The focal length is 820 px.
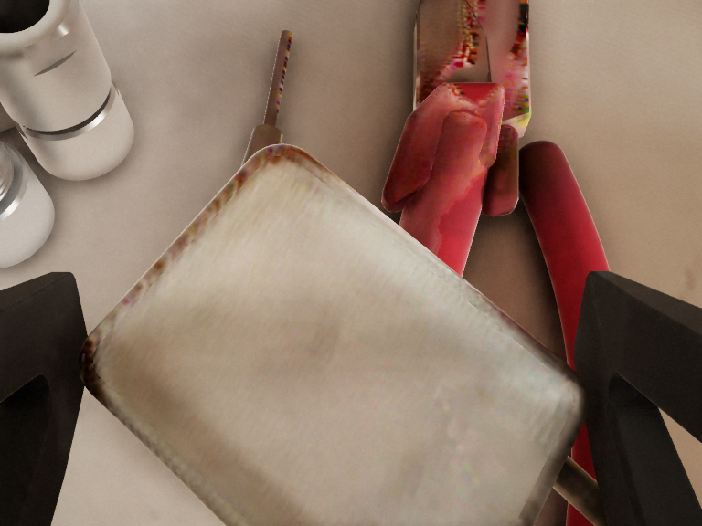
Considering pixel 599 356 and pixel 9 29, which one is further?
pixel 9 29

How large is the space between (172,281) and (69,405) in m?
0.021

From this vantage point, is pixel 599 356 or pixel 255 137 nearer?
pixel 599 356

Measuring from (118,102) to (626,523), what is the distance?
0.513ft

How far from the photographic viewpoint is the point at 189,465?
0.097m

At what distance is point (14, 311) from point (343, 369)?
3.8cm

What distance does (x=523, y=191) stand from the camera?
0.647 feet

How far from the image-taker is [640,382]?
87 millimetres

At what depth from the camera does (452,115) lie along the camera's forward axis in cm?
19.6

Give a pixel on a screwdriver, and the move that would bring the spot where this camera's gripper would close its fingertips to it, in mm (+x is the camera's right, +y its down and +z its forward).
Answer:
[262,131], offset (-20, -40, 99)

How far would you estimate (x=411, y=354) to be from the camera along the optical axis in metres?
0.101

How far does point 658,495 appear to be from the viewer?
0.091m

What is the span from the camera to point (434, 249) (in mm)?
181

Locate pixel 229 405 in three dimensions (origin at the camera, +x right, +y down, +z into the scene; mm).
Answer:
(-15, 17, 99)

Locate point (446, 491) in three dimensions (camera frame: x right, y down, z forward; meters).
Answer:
(0.011, 0.027, 0.097)

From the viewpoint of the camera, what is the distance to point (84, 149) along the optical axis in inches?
7.82
